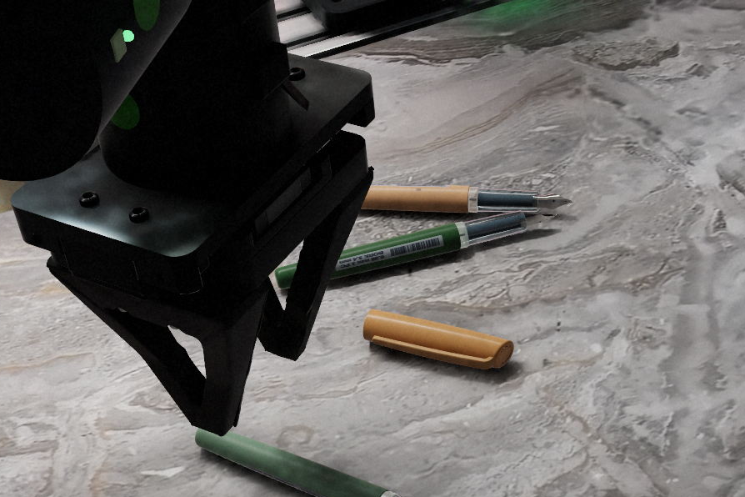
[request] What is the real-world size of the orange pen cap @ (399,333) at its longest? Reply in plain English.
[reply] Approximately 5.9 centimeters.
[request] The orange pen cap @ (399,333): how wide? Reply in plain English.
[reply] My estimate is 1.5 centimeters.
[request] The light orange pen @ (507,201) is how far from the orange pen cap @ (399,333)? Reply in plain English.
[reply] Roughly 9.7 centimeters.
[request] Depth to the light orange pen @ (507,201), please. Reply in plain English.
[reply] Looks like 59.6 centimeters.
